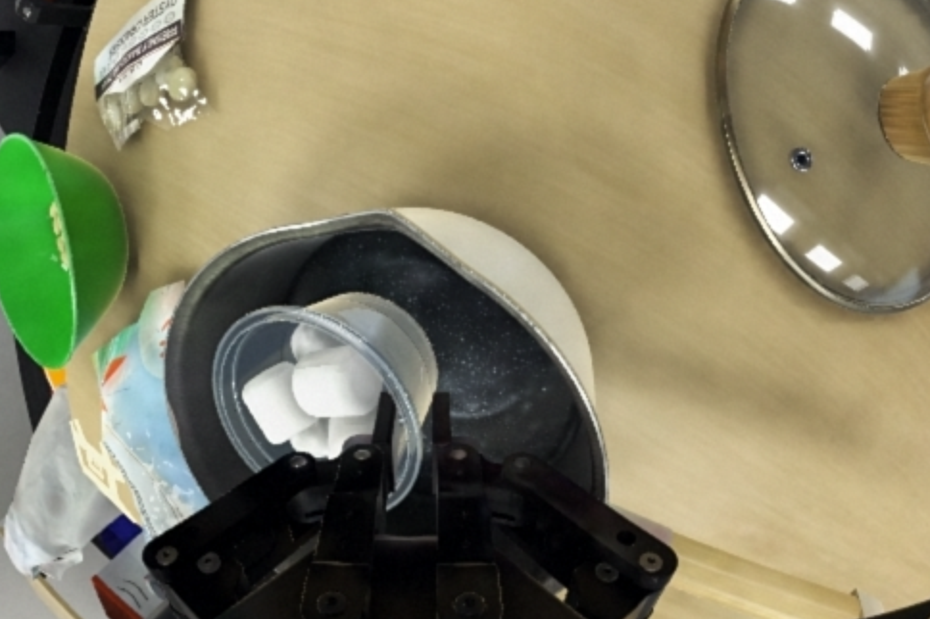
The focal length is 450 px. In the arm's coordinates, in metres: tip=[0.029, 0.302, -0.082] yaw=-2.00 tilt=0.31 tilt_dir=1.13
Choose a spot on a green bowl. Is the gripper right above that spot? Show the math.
Green bowl: at (14, 198)
Where the gripper would land: (418, 406)
Gap right in the image: about -0.316 m
Gap up in the image: about 0.103 m
Image right, in the arm's axes = (cos(yaw), sin(yaw)) = (cos(-2.00), sin(-2.00)) = (-0.416, -0.909)
Image up, in the arm's axes = (-sin(yaw), cos(yaw)) = (0.909, -0.416)
Move = gap right * image right + gap up * image up = -0.316 * (-0.416, -0.909) + 0.103 * (0.909, -0.416) = (0.225, 0.244) m
New position = tip + move = (0.029, 0.302) + (0.225, 0.244) = (0.254, 0.546) m
Length of the move = sqrt(0.225^2 + 0.244^2) = 0.332 m
Lined up (within 0.02 m)? 0.332 >= 0.02, so no
